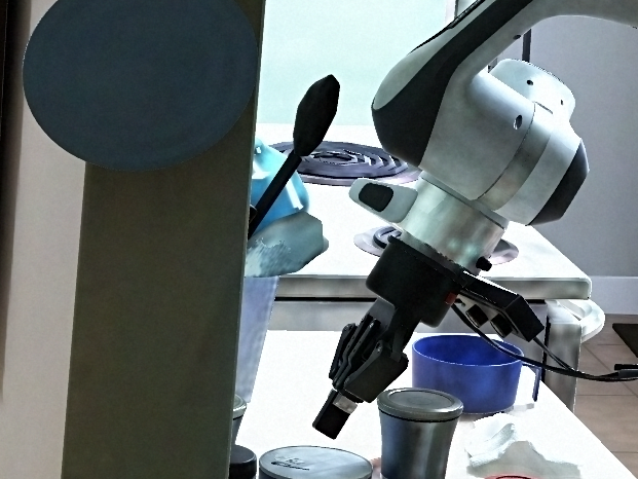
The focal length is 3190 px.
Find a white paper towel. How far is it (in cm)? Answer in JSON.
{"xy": [489, 440], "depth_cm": 290.9}
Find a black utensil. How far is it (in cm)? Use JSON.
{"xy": [323, 101], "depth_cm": 275.8}
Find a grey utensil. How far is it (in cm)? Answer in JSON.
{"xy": [295, 244], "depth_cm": 270.5}
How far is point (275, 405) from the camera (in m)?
3.018
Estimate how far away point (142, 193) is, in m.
1.946
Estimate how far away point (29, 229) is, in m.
2.158
